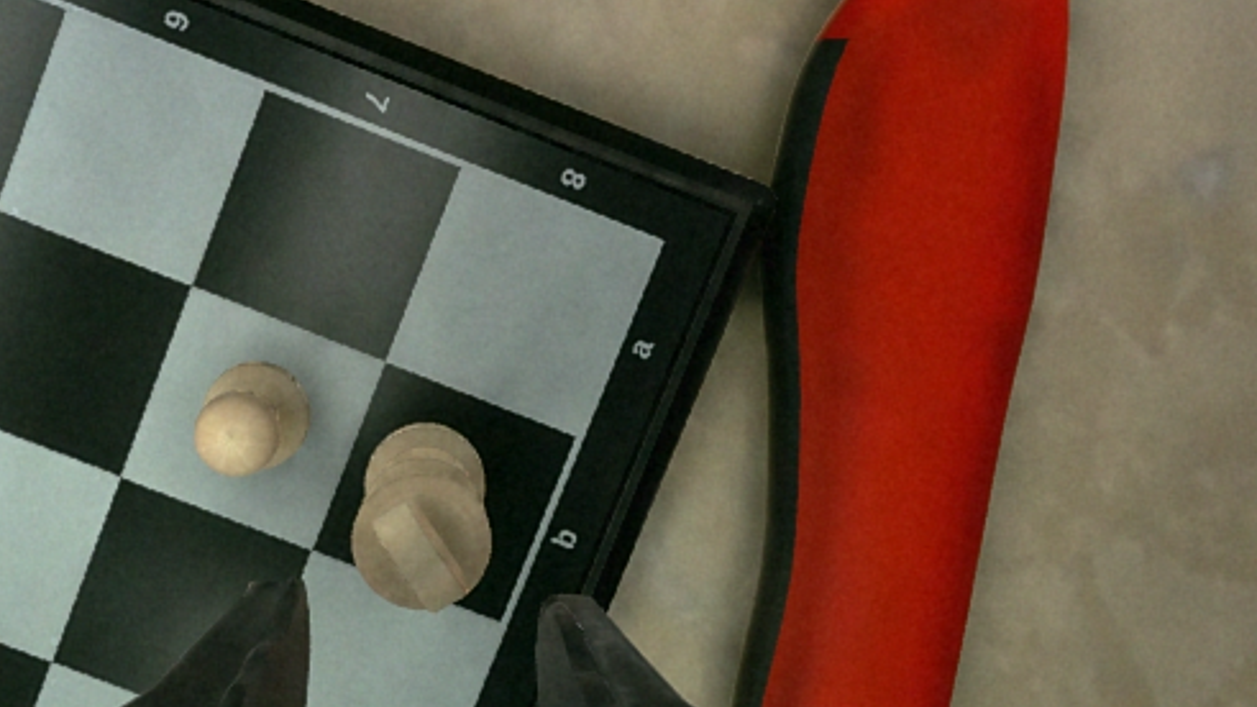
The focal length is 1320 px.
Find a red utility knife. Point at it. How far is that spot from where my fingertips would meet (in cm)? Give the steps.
Where the fingertips would meet: at (419, 577), depth ≈ 14.5 cm
Red utility knife: at (851, 464), depth ≈ 20.7 cm
Ahead = object depth − fingertip depth = 20.7 − 14.5 = 6.2 cm
Right of the fingertips ≈ 6.6 cm
Down from the fingertips ≈ -0.9 cm
Straight-line distance = √(ahead² + right² + down²) = √(6.2² + 6.6² + (-0.9)²) = 9.1 cm
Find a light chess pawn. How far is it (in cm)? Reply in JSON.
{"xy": [267, 423], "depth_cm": 17.7}
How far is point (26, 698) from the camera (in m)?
0.21
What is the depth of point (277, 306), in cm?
20.1
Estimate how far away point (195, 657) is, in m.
0.12
